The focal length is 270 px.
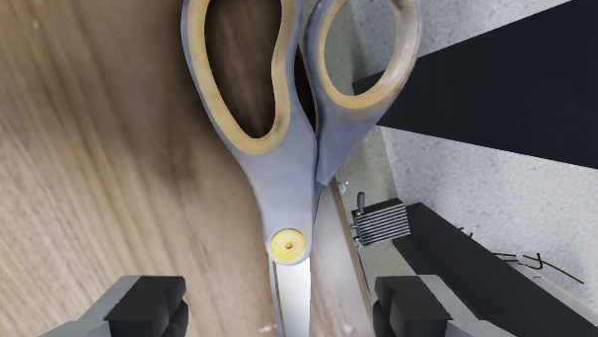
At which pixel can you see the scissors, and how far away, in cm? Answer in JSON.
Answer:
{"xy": [289, 202], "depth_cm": 10.4}

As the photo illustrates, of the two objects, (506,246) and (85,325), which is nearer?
(85,325)

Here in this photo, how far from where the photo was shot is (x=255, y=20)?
9.9 centimetres

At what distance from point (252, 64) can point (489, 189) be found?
3.967 feet

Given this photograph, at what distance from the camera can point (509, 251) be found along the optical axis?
112.0 centimetres

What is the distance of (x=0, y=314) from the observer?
0.398 feet

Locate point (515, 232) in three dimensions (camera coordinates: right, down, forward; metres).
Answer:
(0.845, 0.251, 1.102)

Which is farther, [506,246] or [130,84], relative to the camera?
[506,246]

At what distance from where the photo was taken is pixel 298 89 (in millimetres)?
105

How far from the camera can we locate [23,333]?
124 mm

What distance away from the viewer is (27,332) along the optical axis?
4.88 inches

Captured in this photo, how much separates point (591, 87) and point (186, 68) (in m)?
0.305

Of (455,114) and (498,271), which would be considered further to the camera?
(498,271)

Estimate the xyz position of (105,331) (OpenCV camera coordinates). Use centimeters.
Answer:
(-3.8, 3.1, 5.0)

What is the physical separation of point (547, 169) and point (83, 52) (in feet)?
4.523

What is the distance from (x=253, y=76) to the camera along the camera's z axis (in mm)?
104

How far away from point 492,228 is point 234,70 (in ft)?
4.231

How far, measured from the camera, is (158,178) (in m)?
0.110
